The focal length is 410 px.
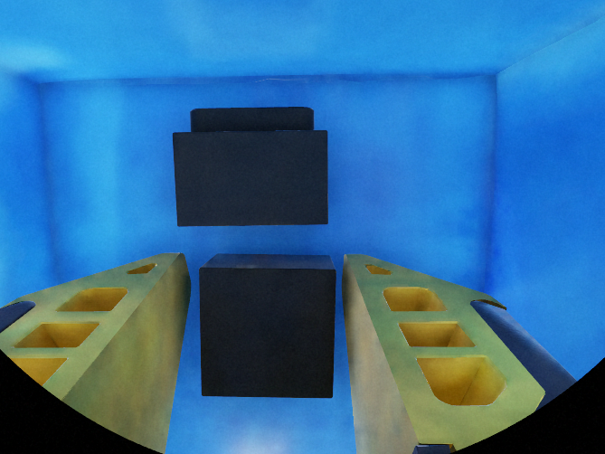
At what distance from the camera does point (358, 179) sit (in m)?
0.12

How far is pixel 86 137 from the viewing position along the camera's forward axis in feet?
0.38

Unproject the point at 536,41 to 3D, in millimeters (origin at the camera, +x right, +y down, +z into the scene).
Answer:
(50, -39, 89)

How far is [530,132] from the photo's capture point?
98 millimetres

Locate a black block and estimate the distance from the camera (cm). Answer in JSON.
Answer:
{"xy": [270, 328], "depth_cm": 9.6}

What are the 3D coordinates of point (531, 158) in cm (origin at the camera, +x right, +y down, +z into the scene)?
(5.4, -1.6, 9.8)

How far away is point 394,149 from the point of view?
115 mm

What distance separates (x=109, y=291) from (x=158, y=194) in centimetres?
3.9

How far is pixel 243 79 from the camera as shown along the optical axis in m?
0.11

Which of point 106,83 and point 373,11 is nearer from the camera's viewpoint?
point 373,11

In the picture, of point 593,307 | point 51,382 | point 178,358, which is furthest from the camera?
point 178,358

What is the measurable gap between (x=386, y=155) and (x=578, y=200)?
48 millimetres

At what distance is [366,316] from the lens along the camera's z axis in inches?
2.98

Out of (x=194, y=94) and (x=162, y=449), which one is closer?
(x=162, y=449)

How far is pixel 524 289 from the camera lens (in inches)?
3.97

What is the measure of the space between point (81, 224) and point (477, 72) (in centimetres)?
11.7

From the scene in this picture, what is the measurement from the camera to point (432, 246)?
0.388 ft

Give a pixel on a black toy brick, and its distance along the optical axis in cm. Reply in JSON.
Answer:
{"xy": [242, 160], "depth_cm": 8.5}

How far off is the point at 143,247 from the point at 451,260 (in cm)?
8.9
